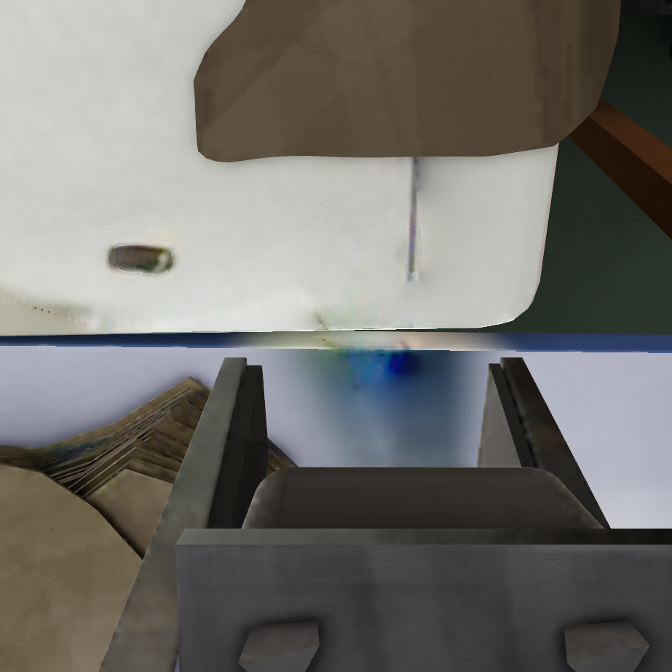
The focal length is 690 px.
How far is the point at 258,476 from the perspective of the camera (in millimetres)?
125

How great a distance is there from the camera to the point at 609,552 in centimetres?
3.5

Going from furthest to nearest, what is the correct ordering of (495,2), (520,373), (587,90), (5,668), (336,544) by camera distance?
(5,668) → (587,90) → (495,2) → (520,373) → (336,544)

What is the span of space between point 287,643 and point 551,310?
4.129ft

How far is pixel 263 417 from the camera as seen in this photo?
131mm

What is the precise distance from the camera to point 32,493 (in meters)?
0.363

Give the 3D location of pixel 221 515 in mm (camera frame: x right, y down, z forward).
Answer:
(-16, 25, 97)

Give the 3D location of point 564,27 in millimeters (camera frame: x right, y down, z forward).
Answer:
(97, -130, 290)

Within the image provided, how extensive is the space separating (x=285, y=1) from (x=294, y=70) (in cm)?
2.7

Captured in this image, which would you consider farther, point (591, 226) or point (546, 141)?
point (591, 226)

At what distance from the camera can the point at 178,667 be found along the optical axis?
7.8cm

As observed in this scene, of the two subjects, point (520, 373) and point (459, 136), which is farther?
point (459, 136)

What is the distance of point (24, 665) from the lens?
1.438 feet

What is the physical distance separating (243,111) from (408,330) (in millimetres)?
966

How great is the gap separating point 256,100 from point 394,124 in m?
0.062

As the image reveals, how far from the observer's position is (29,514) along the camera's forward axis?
37.0 centimetres

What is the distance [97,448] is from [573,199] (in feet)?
3.073

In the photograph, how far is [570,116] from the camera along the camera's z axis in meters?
0.310

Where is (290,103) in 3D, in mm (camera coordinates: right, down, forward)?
(-20, -103, 307)

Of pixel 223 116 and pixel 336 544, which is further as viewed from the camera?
pixel 223 116

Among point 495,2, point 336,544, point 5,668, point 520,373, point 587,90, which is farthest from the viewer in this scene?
point 5,668

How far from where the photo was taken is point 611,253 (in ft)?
3.842

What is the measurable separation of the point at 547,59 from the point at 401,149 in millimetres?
73
